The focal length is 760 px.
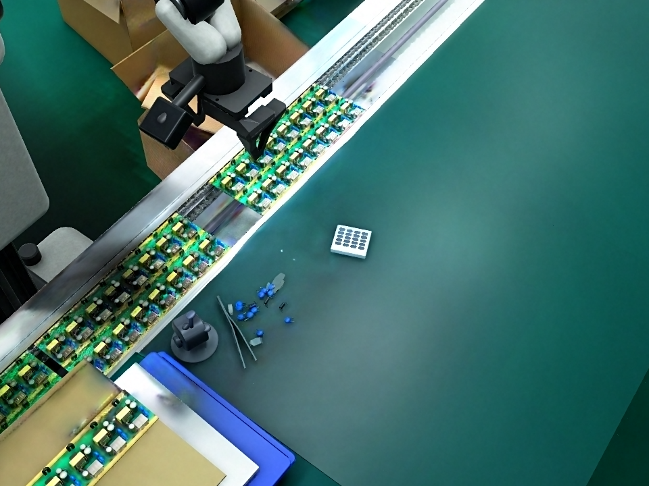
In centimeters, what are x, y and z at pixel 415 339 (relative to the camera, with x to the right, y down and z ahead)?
(10.6, 11.3, 89.2)

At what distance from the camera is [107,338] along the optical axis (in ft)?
2.901

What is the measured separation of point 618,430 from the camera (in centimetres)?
155.9

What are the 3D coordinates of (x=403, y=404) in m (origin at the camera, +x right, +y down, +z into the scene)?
(0.087, 0.179, 0.844)

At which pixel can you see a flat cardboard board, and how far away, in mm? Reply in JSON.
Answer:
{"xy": [69, 414], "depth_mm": 780}

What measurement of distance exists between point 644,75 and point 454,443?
0.677 metres

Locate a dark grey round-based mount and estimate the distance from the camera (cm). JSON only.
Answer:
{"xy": [195, 345], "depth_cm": 85.1}

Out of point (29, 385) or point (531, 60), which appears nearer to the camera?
point (29, 385)

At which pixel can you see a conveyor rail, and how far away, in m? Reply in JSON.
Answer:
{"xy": [210, 158], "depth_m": 1.061}

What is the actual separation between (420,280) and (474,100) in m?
0.332

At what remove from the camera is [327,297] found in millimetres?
922

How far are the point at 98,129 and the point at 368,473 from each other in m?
1.484

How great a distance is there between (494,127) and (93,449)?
27.14 inches

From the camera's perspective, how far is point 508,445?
2.687 ft

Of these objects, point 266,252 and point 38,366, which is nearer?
point 38,366

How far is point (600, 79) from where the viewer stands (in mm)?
1155

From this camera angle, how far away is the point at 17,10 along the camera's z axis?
2.296 metres

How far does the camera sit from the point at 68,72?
2142mm

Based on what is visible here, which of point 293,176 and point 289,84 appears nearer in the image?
point 293,176

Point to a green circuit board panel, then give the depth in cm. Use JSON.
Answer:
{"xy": [260, 191], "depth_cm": 101.7}

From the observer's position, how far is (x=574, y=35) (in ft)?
3.983
